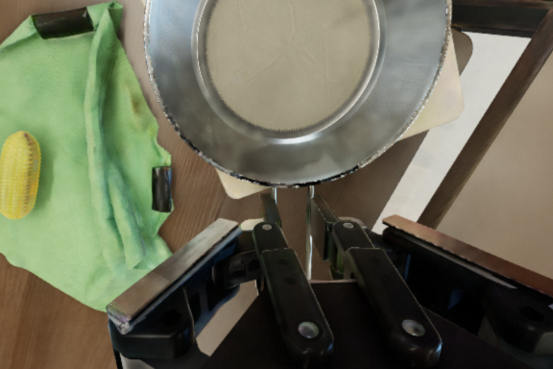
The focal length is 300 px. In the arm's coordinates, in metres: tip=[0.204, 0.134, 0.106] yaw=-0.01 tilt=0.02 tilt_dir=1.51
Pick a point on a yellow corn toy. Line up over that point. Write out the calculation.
Yellow corn toy: at (15, 196)
Where the gripper would land: (266, 150)
Error right in the picture ≈ -0.238 m
Error up in the picture ≈ -0.028 m
Picture right, in the arm's axes = (cos(yaw), sin(yaw)) = (cos(-0.01), sin(-0.01)) = (1.000, -0.010)
Picture up, in the arm's axes = (-sin(yaw), cos(yaw)) = (0.010, 1.000)
Move = error right · picture right + error up · picture up = -0.238 · (1.000, -0.010) + (-0.028) · (0.010, 1.000) = (-0.238, -0.026) m
Target = tip + move = (0.204, 0.134) + (-0.238, -0.026) = (-0.034, 0.108) m
Length of the move = √((-0.238)² + (-0.026)²) = 0.239 m
Lined up already (within 0.02 m)? 0.239 ≥ 0.02, so no
